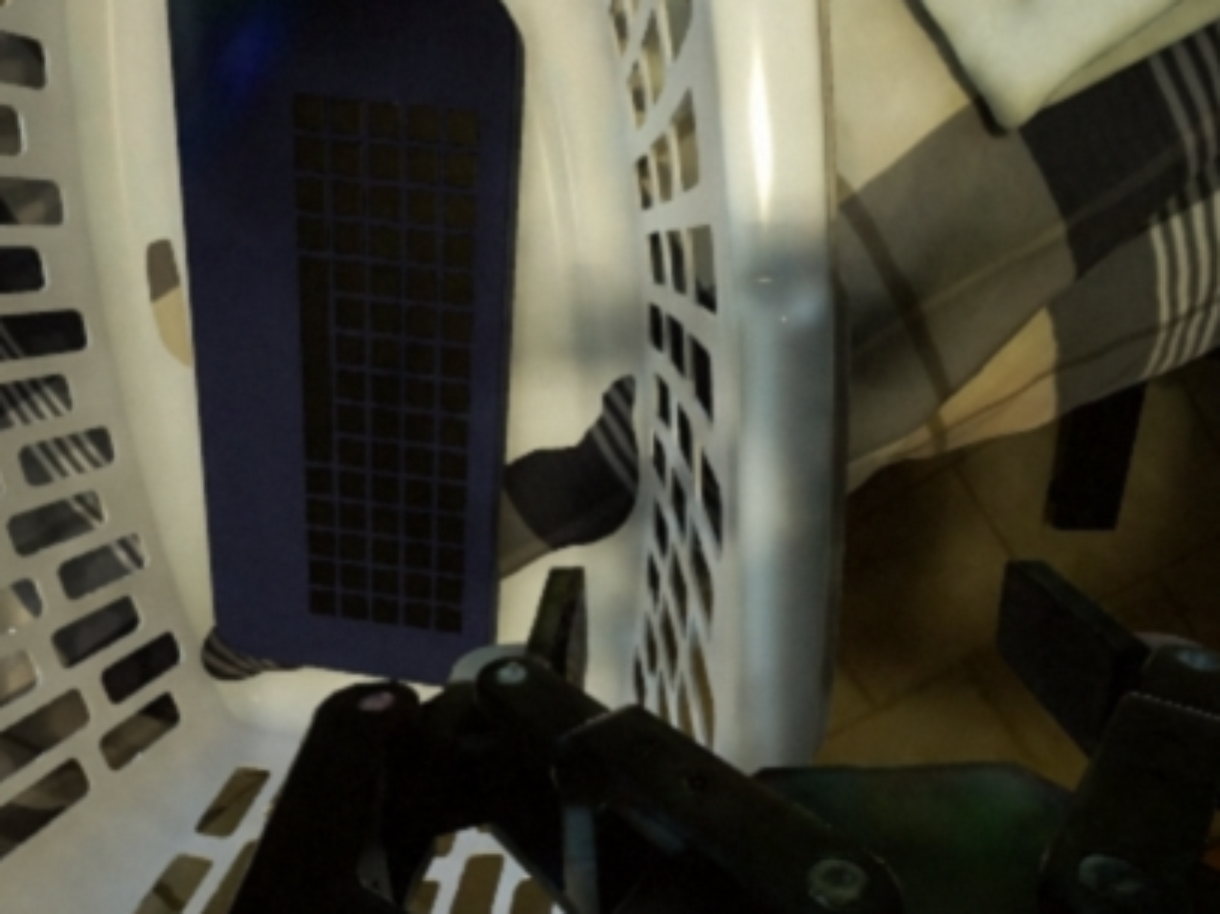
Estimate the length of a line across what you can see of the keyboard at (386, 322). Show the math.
True size ≈ 17.4 cm
Endpoints: (189, 313), (511, 329)
Apparent size = √((511 − 189)² + (329 − 313)²) = 322 px
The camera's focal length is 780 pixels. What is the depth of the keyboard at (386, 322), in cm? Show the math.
Depth = focal length × true size ÷ apparent size = 780 × 17.4 ÷ 322 = 42.1 cm
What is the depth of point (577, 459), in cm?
44.2
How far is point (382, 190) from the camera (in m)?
0.39
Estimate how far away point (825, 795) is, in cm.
9.2
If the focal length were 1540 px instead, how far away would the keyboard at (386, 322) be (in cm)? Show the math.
Depth = focal length × true size ÷ apparent size = 1540 × 17.4 ÷ 322 = 83.2 cm
